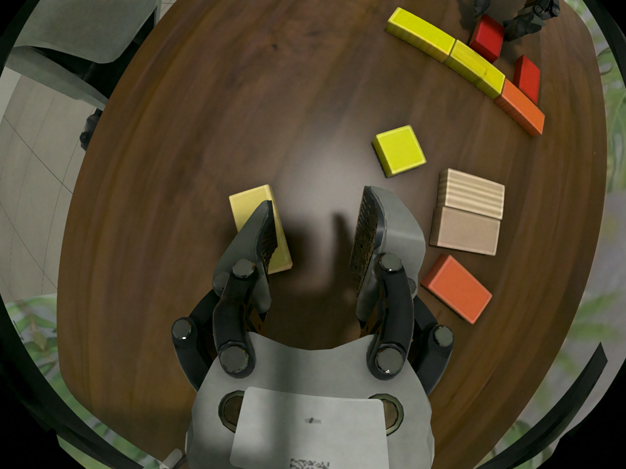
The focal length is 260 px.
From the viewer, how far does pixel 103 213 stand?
0.185 meters

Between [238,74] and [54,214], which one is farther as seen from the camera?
[54,214]

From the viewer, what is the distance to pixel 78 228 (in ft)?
0.611

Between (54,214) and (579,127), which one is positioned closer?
(579,127)

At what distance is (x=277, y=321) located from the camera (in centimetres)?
18.9

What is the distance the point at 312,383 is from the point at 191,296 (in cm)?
16.0

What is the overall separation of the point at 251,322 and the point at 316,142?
0.144 meters

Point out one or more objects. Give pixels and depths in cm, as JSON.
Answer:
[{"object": "red block", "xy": [483, 40], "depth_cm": 15.0}, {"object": "orange block", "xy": [463, 285], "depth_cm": 17.2}, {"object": "plain beige block", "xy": [480, 232], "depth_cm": 16.9}, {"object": "long yellow block", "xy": [489, 78], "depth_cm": 16.2}]

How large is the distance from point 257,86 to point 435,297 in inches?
8.84

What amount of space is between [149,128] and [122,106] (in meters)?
0.054

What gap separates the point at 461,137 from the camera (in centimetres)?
18.0

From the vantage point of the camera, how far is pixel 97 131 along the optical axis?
0.181m

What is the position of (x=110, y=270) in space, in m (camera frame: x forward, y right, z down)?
(0.188, -0.193, 0.034)

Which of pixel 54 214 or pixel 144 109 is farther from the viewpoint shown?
pixel 54 214

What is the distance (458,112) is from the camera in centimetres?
17.9

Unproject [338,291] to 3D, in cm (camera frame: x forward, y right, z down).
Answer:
(18.7, 1.9, 4.3)

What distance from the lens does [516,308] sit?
0.187m

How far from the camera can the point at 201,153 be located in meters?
0.182
